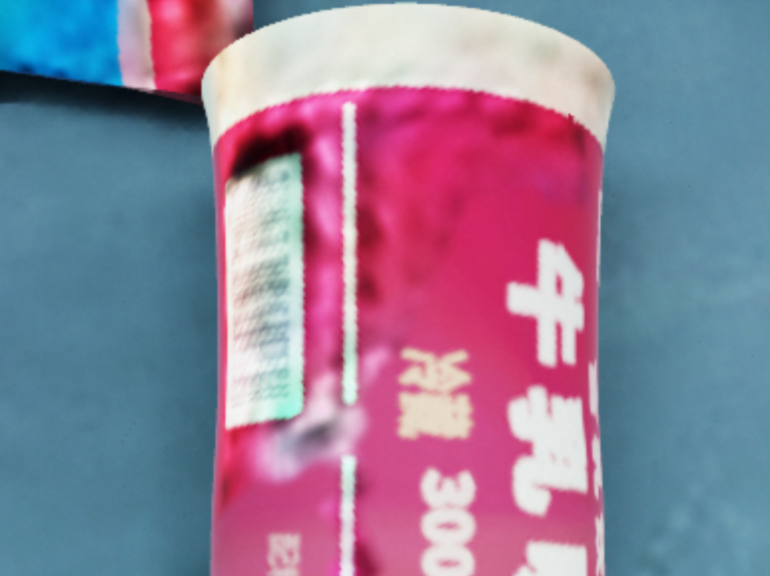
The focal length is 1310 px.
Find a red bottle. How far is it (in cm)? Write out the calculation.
Location: (475, 284)
Endpoints: (213, 479), (602, 479)
Apparent size = 602 - 213 = 389 px
Real size ≈ 4.9 cm
Distance from the camera = focal length * real size / apparent size = 1310 * 4.9 / 389 = 16.5 cm
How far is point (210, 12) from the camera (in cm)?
20.3
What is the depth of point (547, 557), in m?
0.157
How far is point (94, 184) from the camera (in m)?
0.212
